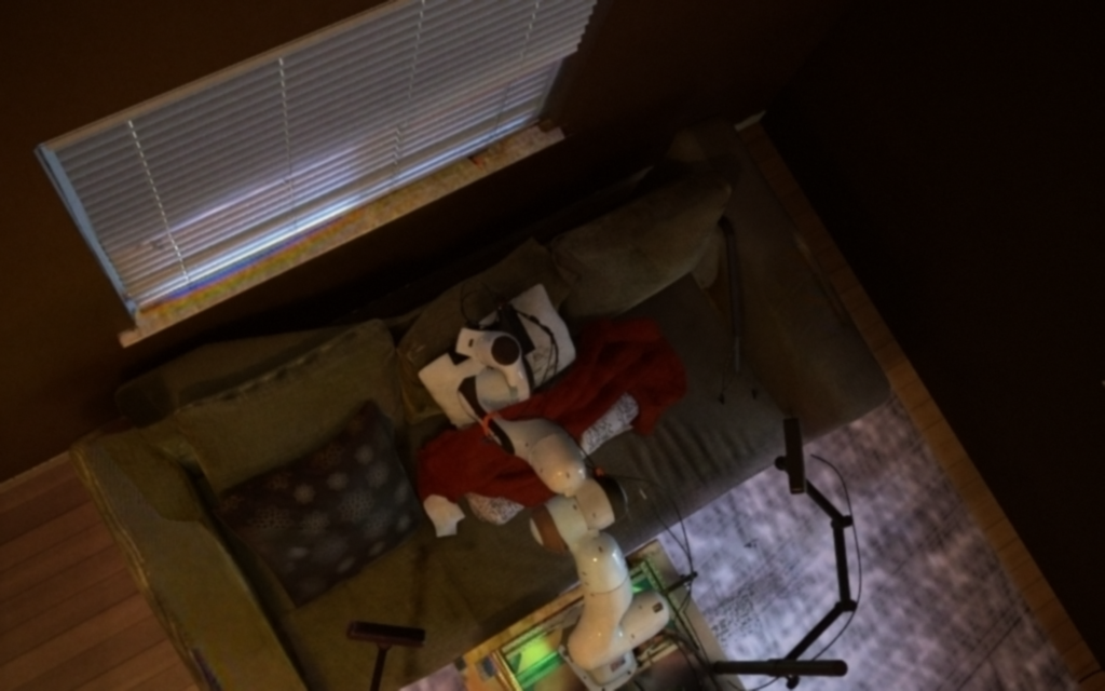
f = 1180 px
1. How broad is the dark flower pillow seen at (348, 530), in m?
0.45 m
